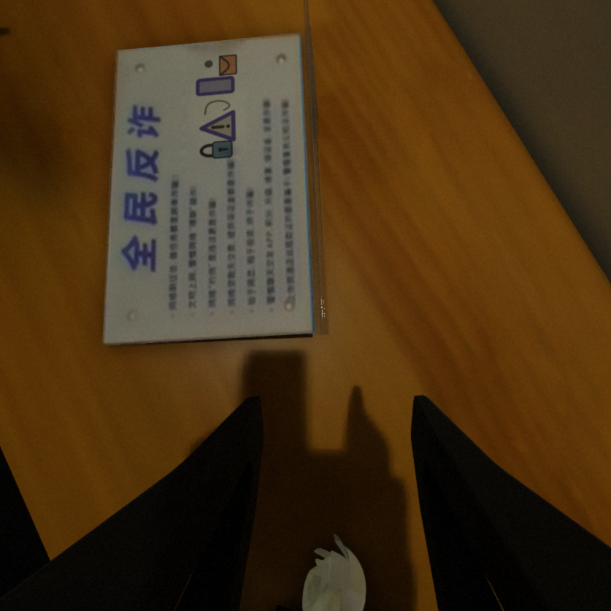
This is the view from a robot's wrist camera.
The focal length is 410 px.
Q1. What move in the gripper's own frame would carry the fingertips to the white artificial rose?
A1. Travel 5 mm to the left, 112 mm down and 14 mm forward.

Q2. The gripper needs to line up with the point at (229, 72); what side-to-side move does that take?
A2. I'd say 54 mm to the left.

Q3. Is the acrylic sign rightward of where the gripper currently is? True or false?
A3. False

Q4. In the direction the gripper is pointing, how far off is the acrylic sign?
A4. About 108 mm.

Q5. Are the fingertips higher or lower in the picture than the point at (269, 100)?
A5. The fingertips are lower in the picture.

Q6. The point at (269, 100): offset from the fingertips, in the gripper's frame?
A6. In the end effector's own frame, reaching the point at (269, 100) takes a move of 33 mm to the left, 69 mm up and 137 mm forward.

